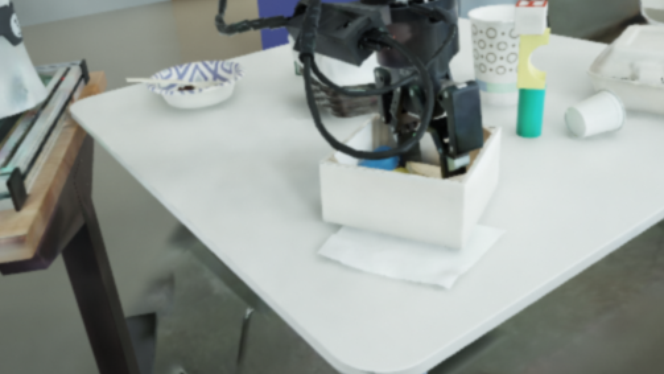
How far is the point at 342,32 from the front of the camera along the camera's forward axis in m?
0.452

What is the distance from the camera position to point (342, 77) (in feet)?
2.513

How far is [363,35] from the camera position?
0.442m

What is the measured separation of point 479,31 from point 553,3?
128.7cm

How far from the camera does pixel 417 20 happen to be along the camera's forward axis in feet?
1.645

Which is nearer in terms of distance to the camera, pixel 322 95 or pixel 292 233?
pixel 292 233

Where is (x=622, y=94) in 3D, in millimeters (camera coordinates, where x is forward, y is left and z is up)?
(749, -347, 111)

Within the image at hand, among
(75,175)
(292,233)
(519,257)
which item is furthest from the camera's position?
(75,175)

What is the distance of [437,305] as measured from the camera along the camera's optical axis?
18.48 inches

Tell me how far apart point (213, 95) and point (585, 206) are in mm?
525

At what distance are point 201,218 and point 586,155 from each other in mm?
413

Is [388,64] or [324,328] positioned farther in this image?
[388,64]

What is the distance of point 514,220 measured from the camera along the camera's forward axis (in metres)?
0.568

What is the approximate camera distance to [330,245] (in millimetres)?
539

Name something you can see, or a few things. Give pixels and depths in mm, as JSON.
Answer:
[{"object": "white paper", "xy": [403, 253], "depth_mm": 528}, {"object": "small white container", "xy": [598, 111], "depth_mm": 687}, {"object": "green block", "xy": [532, 106], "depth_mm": 698}, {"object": "wooden box", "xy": [412, 210], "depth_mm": 529}, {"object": "yellow block", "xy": [530, 78], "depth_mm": 682}]

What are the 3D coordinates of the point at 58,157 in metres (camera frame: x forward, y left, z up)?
(0.811, 0.371, 0.039)

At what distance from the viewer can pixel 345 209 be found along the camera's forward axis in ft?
1.841

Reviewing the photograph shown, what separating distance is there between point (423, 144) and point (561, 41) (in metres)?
0.535
